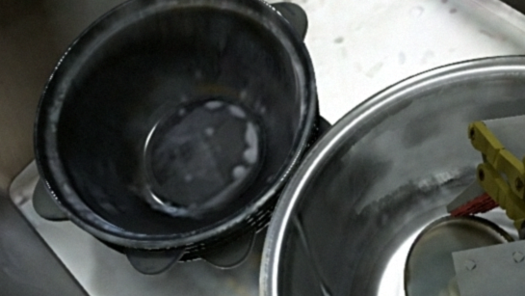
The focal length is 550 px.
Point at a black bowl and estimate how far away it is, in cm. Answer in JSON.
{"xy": [139, 81], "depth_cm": 43.5}
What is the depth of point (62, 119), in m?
0.391
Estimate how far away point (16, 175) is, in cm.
49.5
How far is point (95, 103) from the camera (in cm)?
41.8
